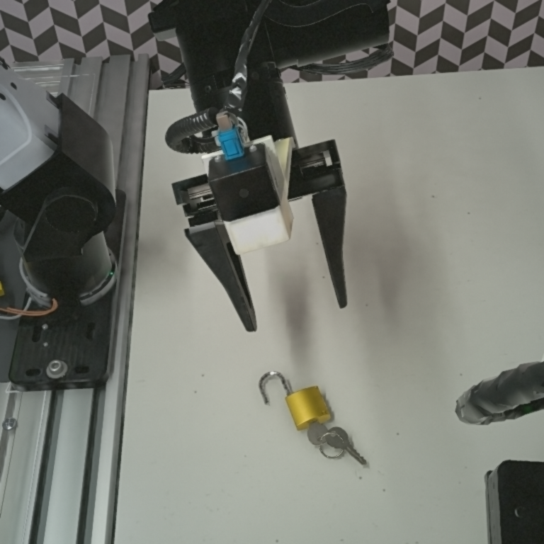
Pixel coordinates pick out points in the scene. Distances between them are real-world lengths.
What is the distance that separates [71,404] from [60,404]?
15 mm

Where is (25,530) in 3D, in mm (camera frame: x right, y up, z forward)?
(-155, -163, 503)

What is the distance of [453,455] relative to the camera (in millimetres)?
525

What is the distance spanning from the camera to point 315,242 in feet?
2.155

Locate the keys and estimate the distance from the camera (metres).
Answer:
(335,441), 0.527 metres

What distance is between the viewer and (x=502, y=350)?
0.579m

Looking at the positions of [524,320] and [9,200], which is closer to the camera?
[9,200]

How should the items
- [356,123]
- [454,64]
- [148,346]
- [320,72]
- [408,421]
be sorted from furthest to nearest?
1. [454,64]
2. [356,123]
3. [148,346]
4. [408,421]
5. [320,72]

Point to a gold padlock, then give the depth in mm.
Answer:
(309, 401), 543 mm

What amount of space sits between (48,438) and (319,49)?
31.9 cm

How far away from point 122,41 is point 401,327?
0.450m

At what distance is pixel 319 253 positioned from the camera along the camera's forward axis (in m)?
0.649

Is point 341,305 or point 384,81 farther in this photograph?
point 384,81

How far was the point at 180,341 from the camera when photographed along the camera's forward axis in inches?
23.46

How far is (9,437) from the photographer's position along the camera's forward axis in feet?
1.829

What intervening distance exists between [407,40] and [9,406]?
1.823 feet

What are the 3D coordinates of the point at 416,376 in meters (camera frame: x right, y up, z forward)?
(0.103, -0.074, 0.567)

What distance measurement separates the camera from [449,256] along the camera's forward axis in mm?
641

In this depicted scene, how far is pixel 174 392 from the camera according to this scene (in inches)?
22.30
